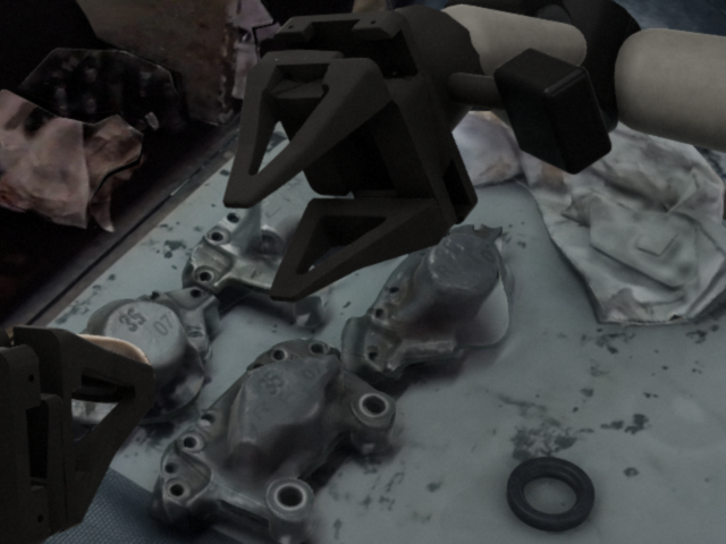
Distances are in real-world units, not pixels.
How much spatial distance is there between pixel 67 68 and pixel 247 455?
34.6cm

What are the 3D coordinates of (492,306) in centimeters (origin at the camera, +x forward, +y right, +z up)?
(89.3, 6.9, -1.8)

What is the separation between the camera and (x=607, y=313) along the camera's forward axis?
3.081 ft

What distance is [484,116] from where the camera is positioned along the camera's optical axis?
997 mm

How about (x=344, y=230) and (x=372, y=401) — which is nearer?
(x=344, y=230)

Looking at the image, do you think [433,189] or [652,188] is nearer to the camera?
[433,189]

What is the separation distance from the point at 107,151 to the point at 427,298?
22.2cm

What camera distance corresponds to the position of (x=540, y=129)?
26.84 inches

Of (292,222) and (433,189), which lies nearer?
(433,189)

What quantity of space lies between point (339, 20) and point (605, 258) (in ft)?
1.039

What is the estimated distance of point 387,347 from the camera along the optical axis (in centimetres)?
88.6

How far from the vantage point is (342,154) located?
745 mm

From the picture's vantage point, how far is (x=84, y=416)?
0.846 meters

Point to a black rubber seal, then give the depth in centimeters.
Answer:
(576, 483), 84.4 centimeters

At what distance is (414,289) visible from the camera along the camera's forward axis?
2.962ft

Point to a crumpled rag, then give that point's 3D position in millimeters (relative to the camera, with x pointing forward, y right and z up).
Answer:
[62,177], at (973, -173, 55)

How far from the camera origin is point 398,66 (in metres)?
0.713

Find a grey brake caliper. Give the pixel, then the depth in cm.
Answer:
(453, 288), 88.1 cm

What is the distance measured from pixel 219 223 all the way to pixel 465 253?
14.4 cm

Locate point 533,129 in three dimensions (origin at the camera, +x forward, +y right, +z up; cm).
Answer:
(68.8, 7.0, 5.8)
